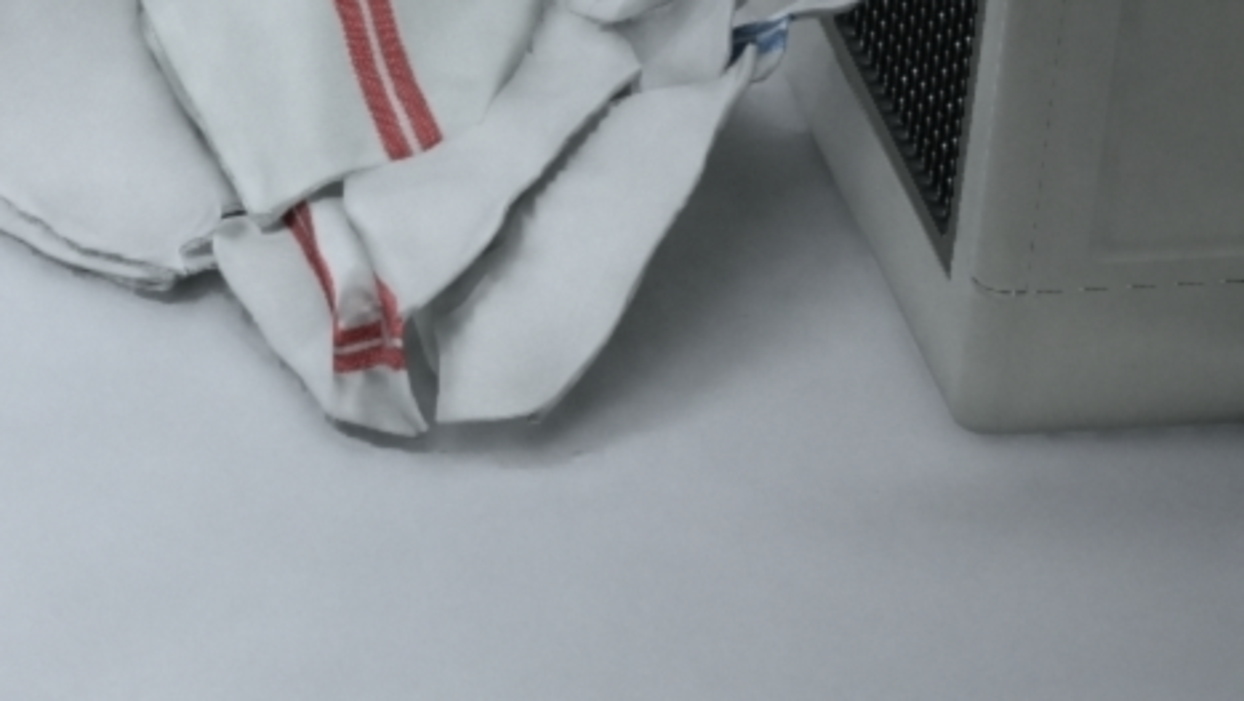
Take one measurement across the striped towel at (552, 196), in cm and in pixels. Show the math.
Real size ≈ 22.4 cm
Edge pixels: (301, 378), (758, 49)
Apparent size = √((758 - 301)² + (378 - 49)²) = 563 px
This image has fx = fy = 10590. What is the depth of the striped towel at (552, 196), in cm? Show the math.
Depth = focal length · real size / apparent size = 10590 · 22.4 / 563 = 421.3 cm
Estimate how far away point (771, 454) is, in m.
4.09
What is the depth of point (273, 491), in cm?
405.0
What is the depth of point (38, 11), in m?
4.23
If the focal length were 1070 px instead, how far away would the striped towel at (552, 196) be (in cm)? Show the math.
Depth = focal length · real size / apparent size = 1070 · 22.4 / 563 = 42.6 cm
